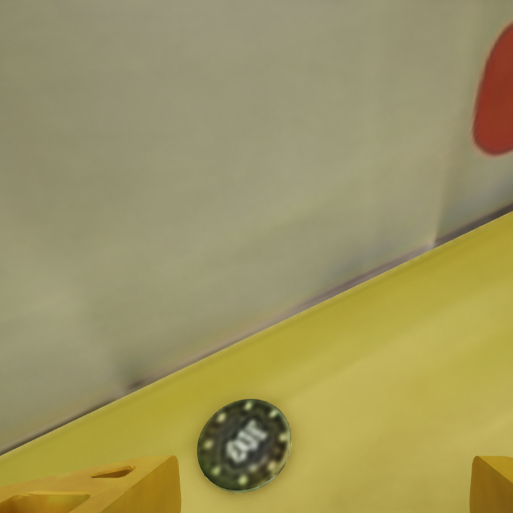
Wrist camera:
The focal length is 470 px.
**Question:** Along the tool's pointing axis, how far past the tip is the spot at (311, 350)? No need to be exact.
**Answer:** around 14 cm

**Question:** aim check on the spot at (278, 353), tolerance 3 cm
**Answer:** no

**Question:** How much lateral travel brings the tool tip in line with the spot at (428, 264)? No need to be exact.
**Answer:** right 6 cm

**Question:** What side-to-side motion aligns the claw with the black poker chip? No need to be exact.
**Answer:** left 4 cm

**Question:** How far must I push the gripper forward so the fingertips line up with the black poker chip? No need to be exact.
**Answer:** around 10 cm

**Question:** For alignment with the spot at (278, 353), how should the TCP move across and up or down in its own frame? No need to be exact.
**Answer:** left 2 cm, down 4 cm

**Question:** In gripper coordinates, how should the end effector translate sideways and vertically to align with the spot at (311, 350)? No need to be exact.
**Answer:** left 1 cm, down 4 cm

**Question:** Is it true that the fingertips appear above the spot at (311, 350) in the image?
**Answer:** no

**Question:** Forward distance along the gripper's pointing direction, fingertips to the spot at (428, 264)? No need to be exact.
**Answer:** around 19 cm

